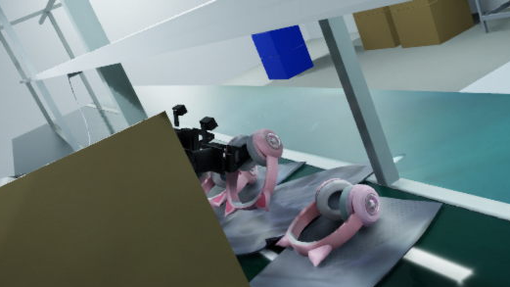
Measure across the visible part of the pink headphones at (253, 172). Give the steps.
Physical size ≈ 18.9 cm
Opposite edges: (252, 210), (255, 131)
Apparent size = √((255 - 252)² + (210 - 131)²) = 79 px
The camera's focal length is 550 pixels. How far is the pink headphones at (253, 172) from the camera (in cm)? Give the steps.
Depth = focal length × physical size / apparent size = 550 × 18.9 / 79 = 131.6 cm
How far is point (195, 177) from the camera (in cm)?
92.3
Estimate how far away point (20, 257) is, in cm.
86.3
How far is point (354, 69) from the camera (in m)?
1.19
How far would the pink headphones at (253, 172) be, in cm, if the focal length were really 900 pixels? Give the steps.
Depth = focal length × physical size / apparent size = 900 × 18.9 / 79 = 215.3 cm
